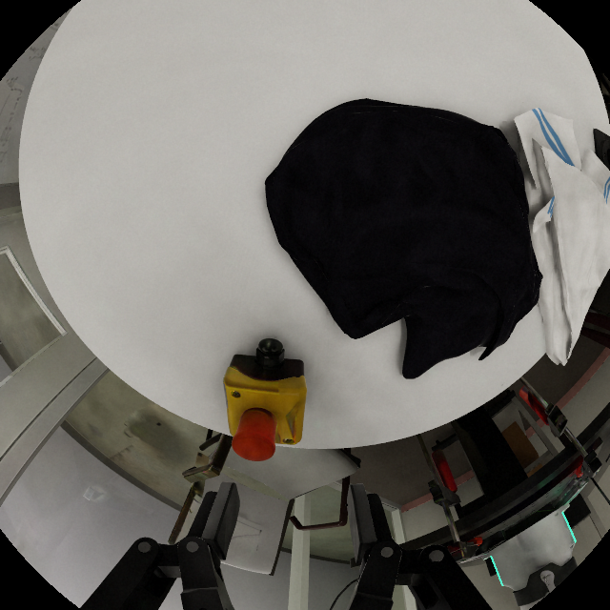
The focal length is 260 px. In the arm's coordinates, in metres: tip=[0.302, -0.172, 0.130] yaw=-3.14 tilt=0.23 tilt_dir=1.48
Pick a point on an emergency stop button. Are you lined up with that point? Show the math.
Emergency stop button: at (274, 412)
Going straight down, the gripper lands at: (302, 335)
Error right in the image: about -0.023 m
Error up in the image: about -0.047 m
Image right, in the arm's axes = (cos(yaw), sin(yaw)) = (cos(-3.14), sin(-3.14)) = (-1.000, -0.002)
Image up, in the arm's axes = (-sin(yaw), cos(yaw)) = (0.002, -1.000)
Move = error right * image right + error up * image up = -0.023 * (-1.000, -0.002) + (-0.047) * (0.002, -1.000) = (0.023, 0.047) m
Goal = tip + move = (0.302, -0.172) + (0.023, 0.047) = (0.325, -0.125) m
Distance to move = sqrt(0.023^2 + 0.047^2) = 0.052 m
Lined up (within 0.02 m)? 0.052 >= 0.02, so no
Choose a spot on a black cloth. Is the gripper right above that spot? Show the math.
Black cloth: at (359, 209)
Going straight down, the gripper lands at: (302, 335)
Error right in the image: about 0.045 m
Error up in the image: about 0.123 m
Image right, in the arm's axes = (cos(yaw), sin(yaw)) = (cos(-3.14), sin(-3.14)) = (-1.000, -0.002)
Image up, in the arm's axes = (-sin(yaw), cos(yaw)) = (0.002, -1.000)
Move = error right * image right + error up * image up = 0.045 * (-1.000, -0.002) + 0.123 * (0.002, -1.000) = (-0.045, -0.123) m
Goal = tip + move = (0.302, -0.172) + (-0.045, -0.123) = (0.257, -0.295) m
Distance to move = sqrt((-0.045)^2 + (-0.123)^2) = 0.131 m
Lined up (within 0.02 m)? 0.131 >= 0.02, so no
